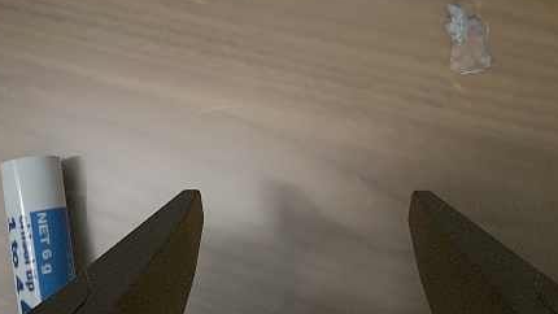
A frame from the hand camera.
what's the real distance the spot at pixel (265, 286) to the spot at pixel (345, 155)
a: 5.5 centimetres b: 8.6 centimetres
a
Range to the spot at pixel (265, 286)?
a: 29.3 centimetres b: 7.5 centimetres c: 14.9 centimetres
c
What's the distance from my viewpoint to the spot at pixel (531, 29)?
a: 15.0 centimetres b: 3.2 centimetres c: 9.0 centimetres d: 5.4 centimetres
a
